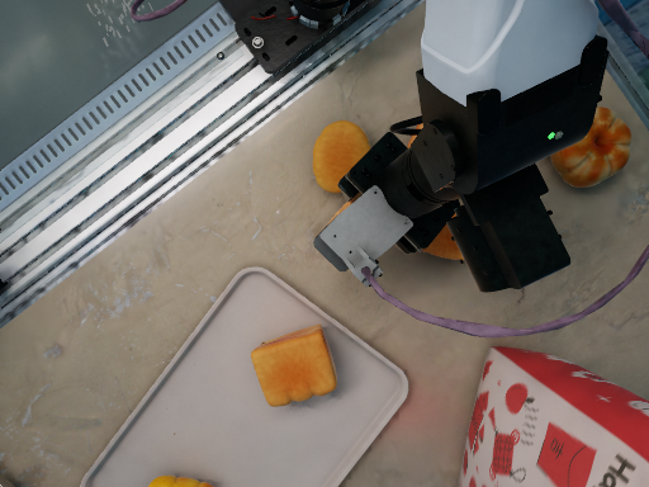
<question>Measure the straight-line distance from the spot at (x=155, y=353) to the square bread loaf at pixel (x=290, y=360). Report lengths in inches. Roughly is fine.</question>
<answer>Around 7 inches.</answer>
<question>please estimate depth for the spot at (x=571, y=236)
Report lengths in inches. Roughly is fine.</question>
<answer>20 inches from the camera.</answer>
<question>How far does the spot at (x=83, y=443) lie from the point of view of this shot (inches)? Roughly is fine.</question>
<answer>The camera is 20 inches from the spot at (x=83, y=443).</answer>
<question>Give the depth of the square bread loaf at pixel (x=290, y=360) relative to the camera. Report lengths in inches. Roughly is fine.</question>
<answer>I'd estimate 17 inches.</answer>
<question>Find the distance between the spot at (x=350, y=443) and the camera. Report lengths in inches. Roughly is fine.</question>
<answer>Its depth is about 20 inches.</answer>
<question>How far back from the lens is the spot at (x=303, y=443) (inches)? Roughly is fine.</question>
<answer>Roughly 20 inches from the viewpoint.</answer>
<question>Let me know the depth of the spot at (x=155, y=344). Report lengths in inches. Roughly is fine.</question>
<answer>I'd say 20 inches.</answer>
